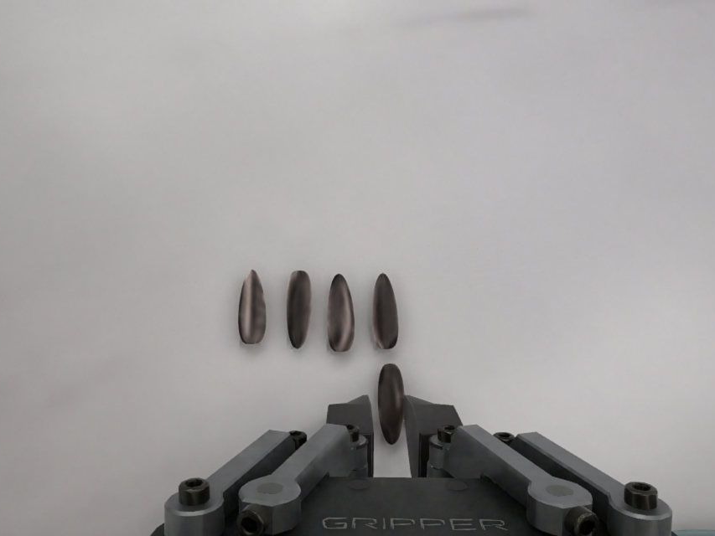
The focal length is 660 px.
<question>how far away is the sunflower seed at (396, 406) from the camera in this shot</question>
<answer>about 22.8 cm</answer>
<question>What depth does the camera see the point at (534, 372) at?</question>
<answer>about 23.8 cm</answer>
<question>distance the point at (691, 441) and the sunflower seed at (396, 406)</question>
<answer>about 10.3 cm</answer>
